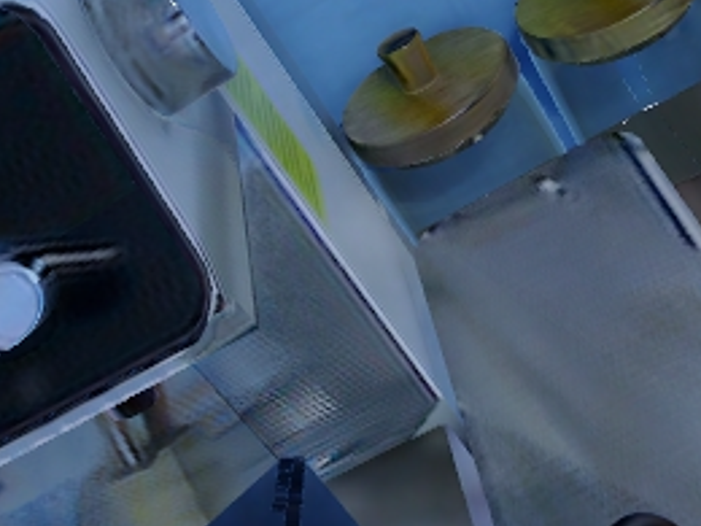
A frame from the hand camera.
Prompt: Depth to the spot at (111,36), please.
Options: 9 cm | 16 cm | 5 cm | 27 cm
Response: 27 cm

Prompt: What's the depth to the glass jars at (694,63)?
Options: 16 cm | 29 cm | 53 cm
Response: 53 cm

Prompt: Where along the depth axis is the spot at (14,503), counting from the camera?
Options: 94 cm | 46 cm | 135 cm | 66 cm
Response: 46 cm

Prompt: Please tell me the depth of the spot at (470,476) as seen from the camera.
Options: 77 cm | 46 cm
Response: 46 cm

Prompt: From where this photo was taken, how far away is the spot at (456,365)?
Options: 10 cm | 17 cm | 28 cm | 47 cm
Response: 47 cm

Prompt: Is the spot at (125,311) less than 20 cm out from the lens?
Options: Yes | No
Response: No

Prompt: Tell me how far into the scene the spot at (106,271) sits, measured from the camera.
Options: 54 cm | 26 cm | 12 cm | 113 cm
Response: 26 cm

